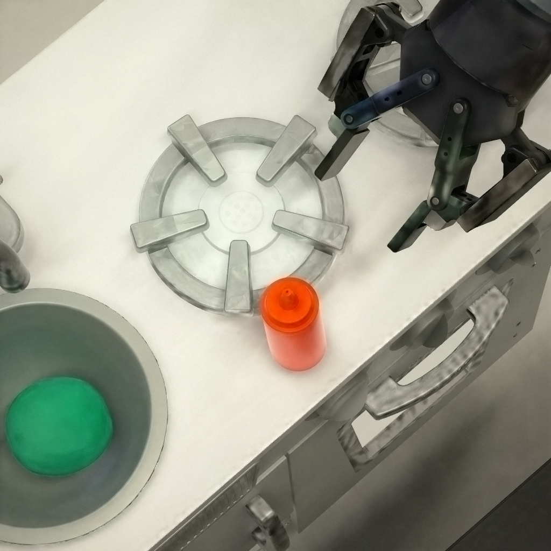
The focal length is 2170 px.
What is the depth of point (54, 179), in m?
1.409
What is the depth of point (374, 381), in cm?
145.8
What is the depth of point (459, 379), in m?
1.695
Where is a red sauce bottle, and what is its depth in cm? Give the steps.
Location: (292, 340)
Edges: (265, 330), (321, 318)
Span in the image = sqrt((321 - 265)^2 + (330 - 318)^2) = 57 px
True span ≈ 3.5 cm
Depth = focal length * true span / span in the image = 2170 * 3.5 / 57 = 133.2 cm
